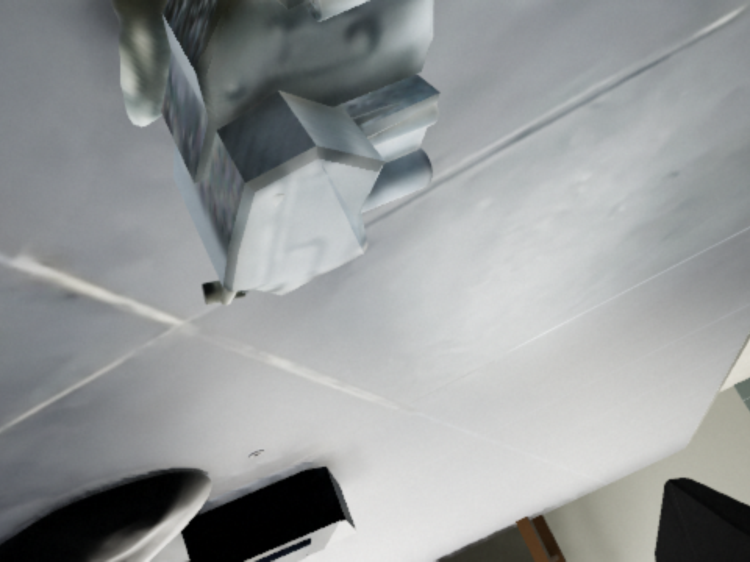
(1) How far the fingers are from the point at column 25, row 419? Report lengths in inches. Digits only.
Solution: 15.1
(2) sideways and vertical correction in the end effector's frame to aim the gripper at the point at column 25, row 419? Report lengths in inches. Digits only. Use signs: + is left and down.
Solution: [+5.8, +7.2]
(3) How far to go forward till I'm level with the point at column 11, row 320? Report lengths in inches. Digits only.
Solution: 9.2
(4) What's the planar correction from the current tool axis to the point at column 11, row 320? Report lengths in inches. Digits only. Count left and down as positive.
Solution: [+4.8, +3.4]
